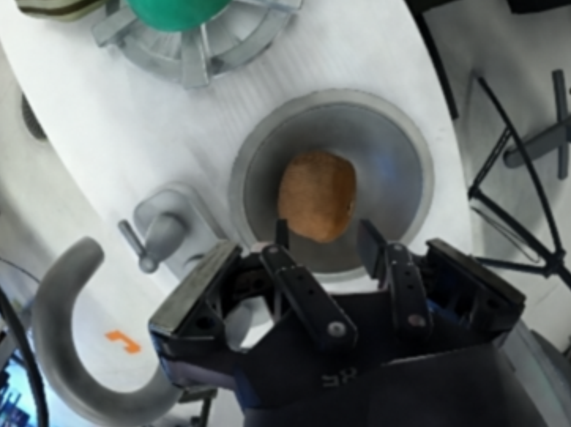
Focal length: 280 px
### To pick up the brown rounded block at [325, 196], how wide is it across, in inches? Answer in a sentence.
The brown rounded block at [325, 196] is approximately 2.5 inches in width.

### Identify the one closer to the camera: the brown rounded block at [325, 196] or the tap spout at [59, 361]. Answer in a sentence.
Depth-wise, of the brown rounded block at [325, 196] and the tap spout at [59, 361], the nearer is the tap spout.

### How far is the tap spout at [59, 361] away from the tap knob at [161, 248], in inches? Answer in a sentence.
Between the tap spout at [59, 361] and the tap knob at [161, 248], the distance is 4.1 inches.

